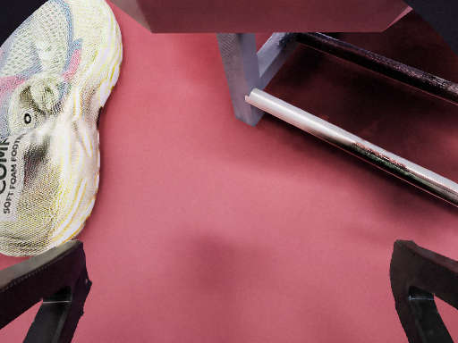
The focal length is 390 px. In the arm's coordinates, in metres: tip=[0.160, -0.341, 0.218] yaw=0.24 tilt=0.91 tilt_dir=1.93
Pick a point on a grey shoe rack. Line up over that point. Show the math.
Grey shoe rack: at (240, 48)
Where the gripper would land: (264, 312)
Error right in the image ~ -0.004 m
Error up in the image ~ 0.130 m
Image right, in the arm's axes = (cos(yaw), sin(yaw)) = (cos(0.24), sin(0.24)) = (0.971, 0.238)
Image up, in the arm's axes = (-sin(yaw), cos(yaw)) = (-0.238, 0.971)
Move = error right * image right + error up * image up = -0.004 * (0.971, 0.238) + 0.130 * (-0.238, 0.971) = (-0.035, 0.125) m
Goal = tip + move = (0.160, -0.341) + (-0.035, 0.125) = (0.125, -0.216) m
Length of the move = sqrt((-0.035)**2 + 0.125**2) = 0.130 m
Lined up already (within 0.02 m)? 0.130 >= 0.02, so no
